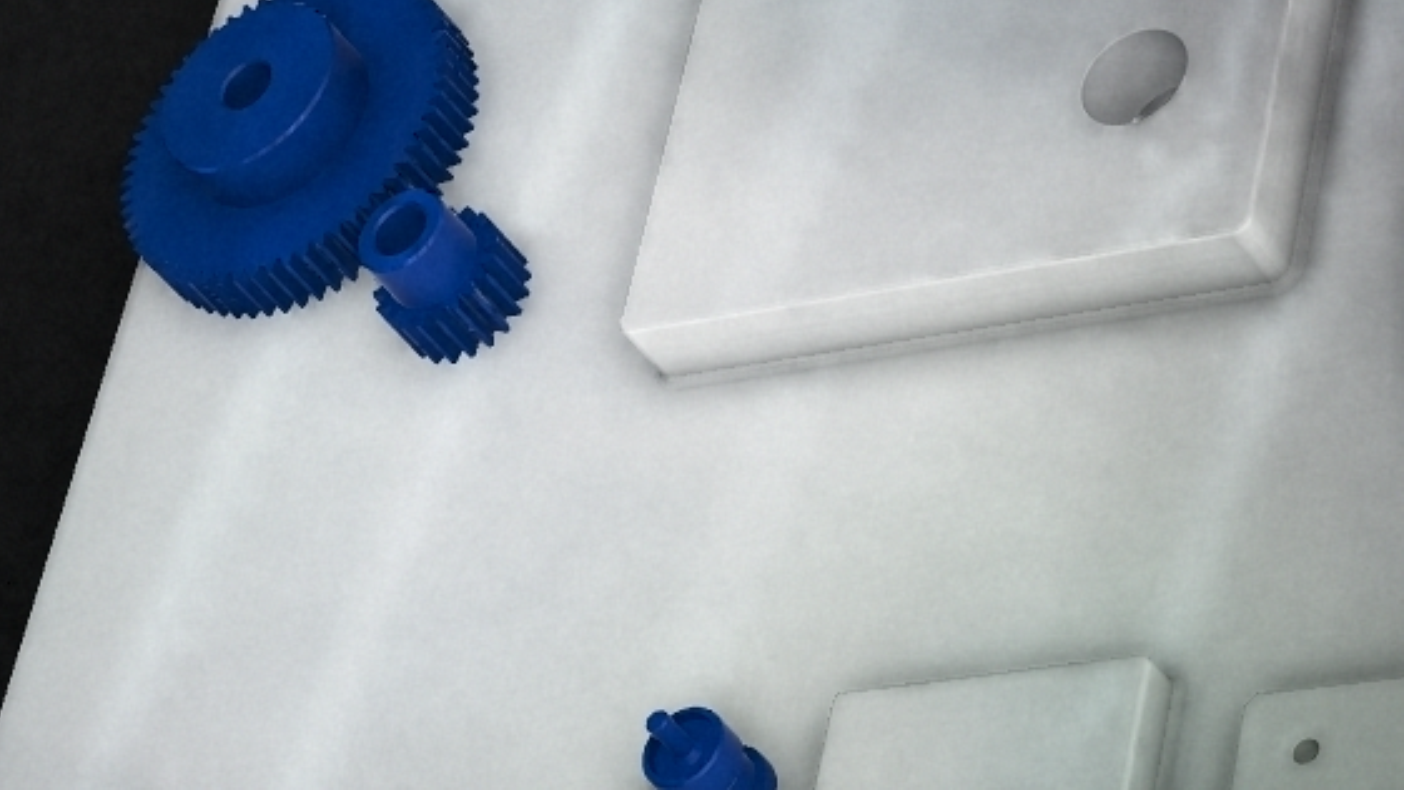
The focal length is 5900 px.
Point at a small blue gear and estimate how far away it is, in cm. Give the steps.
Pixel: (417, 249)
Endpoints: (378, 206), (493, 330)
Size in the image = sqrt((493 - 378)^2 + (330 - 206)^2) = 169 px
Actual size ≈ 2.6 cm
Depth = focal length * actual size / size in the image = 5900 * 2.6 / 169 = 90.8 cm
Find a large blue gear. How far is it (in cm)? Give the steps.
Pixel: (279, 91)
Endpoints: (159, 275), (438, 5)
Size in the image = sqrt((438 - 159)^2 + (275 - 5)^2) = 388 px
Actual size ≈ 6.2 cm
Depth = focal length * actual size / size in the image = 5900 * 6.2 / 388 = 94.3 cm
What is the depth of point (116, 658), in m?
0.91
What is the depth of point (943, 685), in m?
0.80
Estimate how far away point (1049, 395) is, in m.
0.84
